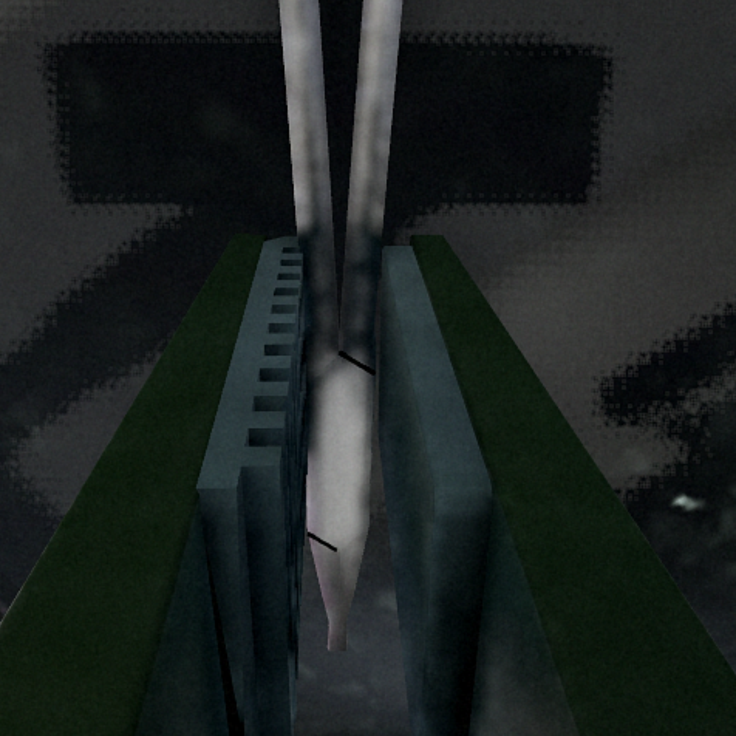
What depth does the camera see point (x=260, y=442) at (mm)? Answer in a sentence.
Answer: It's roughly 44mm from the lens.
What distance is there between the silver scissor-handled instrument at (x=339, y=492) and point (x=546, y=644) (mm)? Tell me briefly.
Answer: ~58mm
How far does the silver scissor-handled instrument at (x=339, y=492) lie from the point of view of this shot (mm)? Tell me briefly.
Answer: 87mm, roughly.
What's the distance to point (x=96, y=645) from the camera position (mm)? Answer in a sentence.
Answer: Point (x=96, y=645) sits about 28mm away.
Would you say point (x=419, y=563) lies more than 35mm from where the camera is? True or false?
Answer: True
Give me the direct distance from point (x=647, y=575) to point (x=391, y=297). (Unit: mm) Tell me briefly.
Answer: Around 39mm, point to point.
